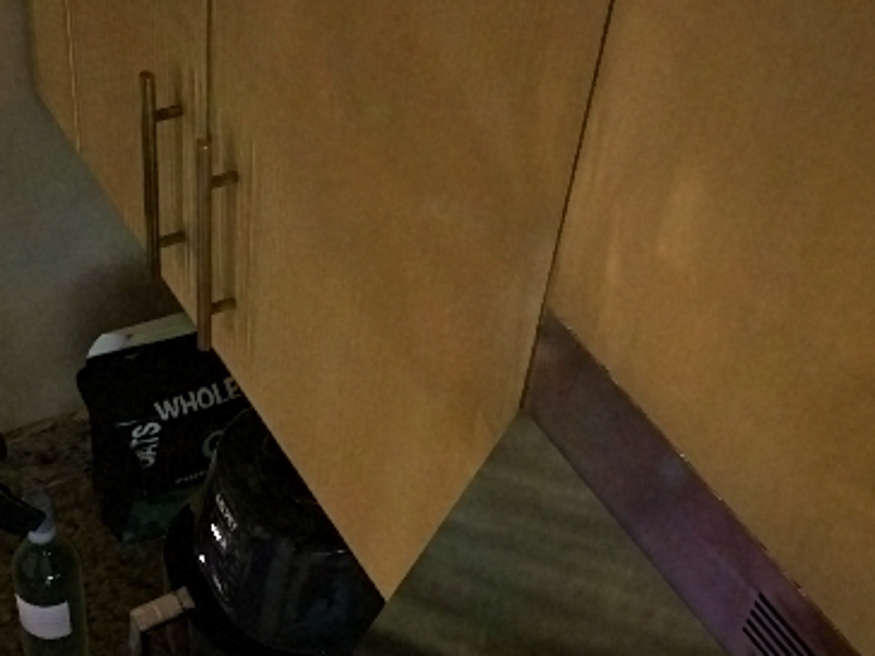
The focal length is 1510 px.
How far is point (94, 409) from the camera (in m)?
1.815
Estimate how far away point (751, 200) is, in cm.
62.9
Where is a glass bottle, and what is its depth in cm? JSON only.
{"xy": [58, 577], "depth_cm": 160.5}
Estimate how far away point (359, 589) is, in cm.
156.9
